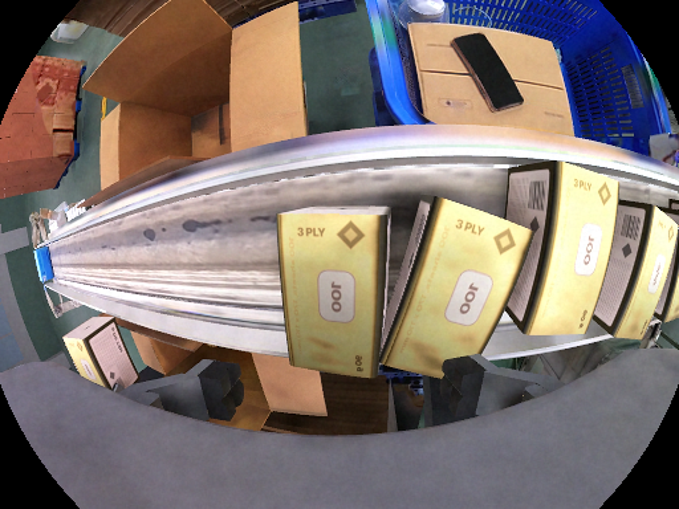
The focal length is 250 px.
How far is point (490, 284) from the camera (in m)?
0.131
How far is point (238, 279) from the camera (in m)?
0.268
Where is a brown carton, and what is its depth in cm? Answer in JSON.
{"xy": [447, 76], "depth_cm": 34.0}
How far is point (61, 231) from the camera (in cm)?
42.0
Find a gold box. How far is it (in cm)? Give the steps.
Position in the image: (313, 240)
Endpoints: (281, 291), (386, 291)
Apparent size = 386 - 281 = 105 px
Real size ≈ 6.9 cm
Depth = focal length * real size / apparent size = 250 * 6.9 / 105 = 16.4 cm
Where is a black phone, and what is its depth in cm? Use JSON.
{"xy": [503, 90], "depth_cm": 31.4}
